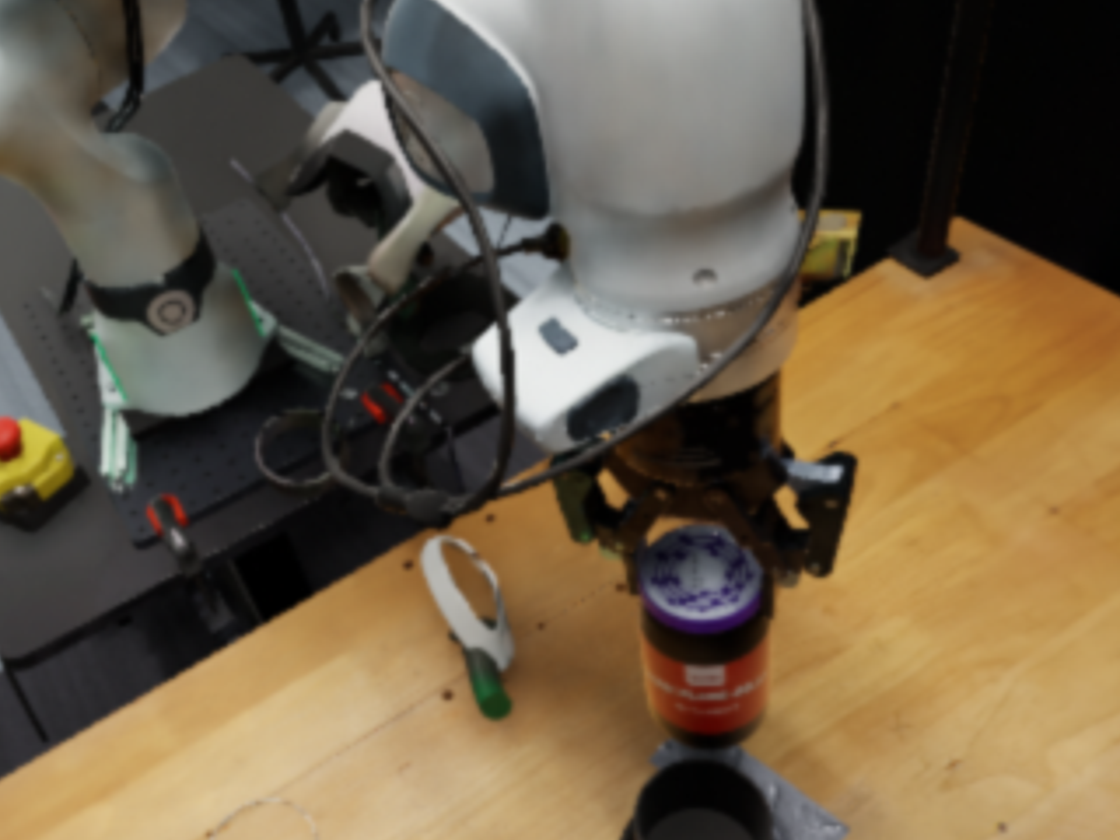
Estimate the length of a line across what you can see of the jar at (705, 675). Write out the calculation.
Real span ≈ 6.7 cm
Edge pixels: (644, 675), (770, 675)
Span in the image = 770 - 644 = 126 px
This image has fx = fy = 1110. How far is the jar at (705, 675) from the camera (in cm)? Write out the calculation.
Distance = focal length × real span / span in the image = 1110 × 6.7 / 126 = 59.0 cm
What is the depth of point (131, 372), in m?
1.038
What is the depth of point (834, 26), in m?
1.107
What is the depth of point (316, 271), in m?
1.239
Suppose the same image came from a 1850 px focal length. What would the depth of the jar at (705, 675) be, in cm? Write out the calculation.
Distance = focal length × real span / span in the image = 1850 × 6.7 / 126 = 98.4 cm
